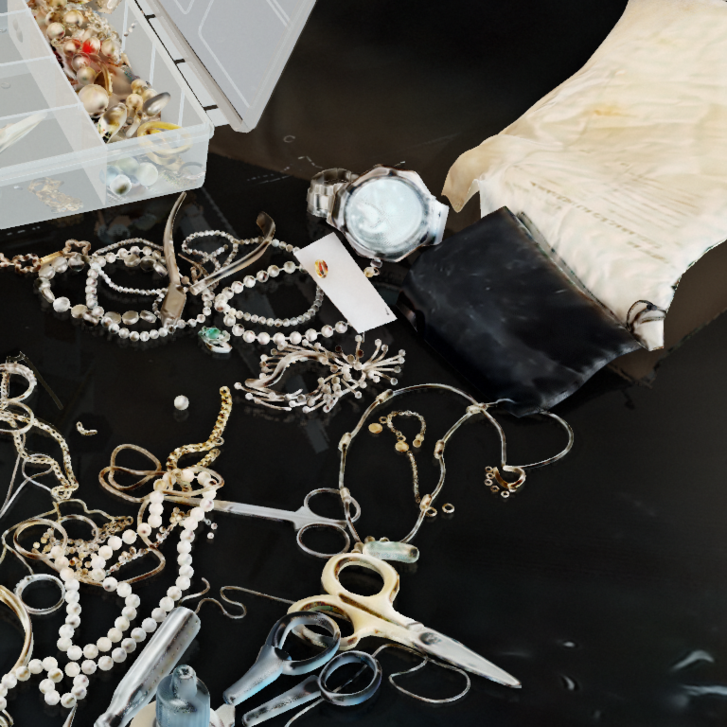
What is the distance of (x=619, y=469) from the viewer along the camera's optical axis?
123.4 centimetres

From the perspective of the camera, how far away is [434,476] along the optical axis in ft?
3.998

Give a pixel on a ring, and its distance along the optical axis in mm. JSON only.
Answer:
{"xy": [210, 336], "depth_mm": 1272}

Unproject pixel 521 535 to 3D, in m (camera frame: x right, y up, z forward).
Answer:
(0.075, -0.082, 1.195)

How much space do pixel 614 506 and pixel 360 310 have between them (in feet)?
0.567

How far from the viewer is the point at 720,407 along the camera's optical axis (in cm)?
127.3

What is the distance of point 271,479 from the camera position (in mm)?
1207

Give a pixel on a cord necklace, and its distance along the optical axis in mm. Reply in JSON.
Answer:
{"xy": [377, 551], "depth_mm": 1168}

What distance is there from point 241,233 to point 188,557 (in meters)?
0.242

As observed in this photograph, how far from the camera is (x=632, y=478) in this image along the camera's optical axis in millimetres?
1230

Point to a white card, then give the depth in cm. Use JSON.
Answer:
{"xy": [363, 309], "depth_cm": 128.9}

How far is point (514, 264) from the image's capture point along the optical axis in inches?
50.91

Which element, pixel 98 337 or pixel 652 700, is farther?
pixel 98 337

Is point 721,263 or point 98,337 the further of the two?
point 721,263

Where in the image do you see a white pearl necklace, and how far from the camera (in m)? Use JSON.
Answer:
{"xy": [168, 601], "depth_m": 1.136}

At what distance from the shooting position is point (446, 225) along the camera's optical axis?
4.460 ft

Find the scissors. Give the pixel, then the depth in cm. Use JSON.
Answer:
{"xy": [238, 693], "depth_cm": 109.5}

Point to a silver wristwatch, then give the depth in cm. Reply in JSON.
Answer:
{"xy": [388, 217], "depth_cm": 131.6}

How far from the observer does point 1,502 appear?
1.181 m

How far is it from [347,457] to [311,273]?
127 mm

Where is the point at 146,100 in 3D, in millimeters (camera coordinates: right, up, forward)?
(-118, 143, 1368)

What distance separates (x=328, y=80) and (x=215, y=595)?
0.403 m

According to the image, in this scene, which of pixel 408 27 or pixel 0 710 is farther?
pixel 408 27
